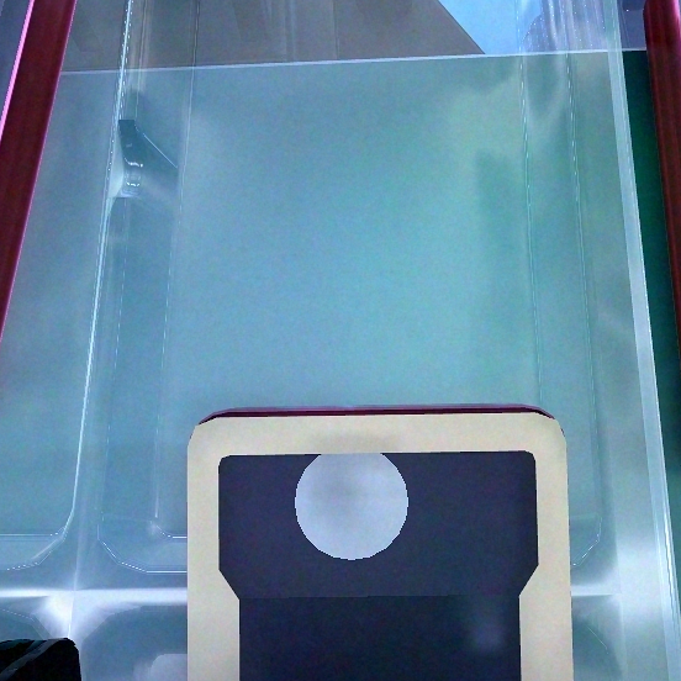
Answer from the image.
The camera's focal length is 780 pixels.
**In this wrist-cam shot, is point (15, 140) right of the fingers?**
No

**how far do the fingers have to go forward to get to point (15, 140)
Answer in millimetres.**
72 mm forward.

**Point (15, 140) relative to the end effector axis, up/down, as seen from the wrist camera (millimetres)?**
Jog 62 mm up.

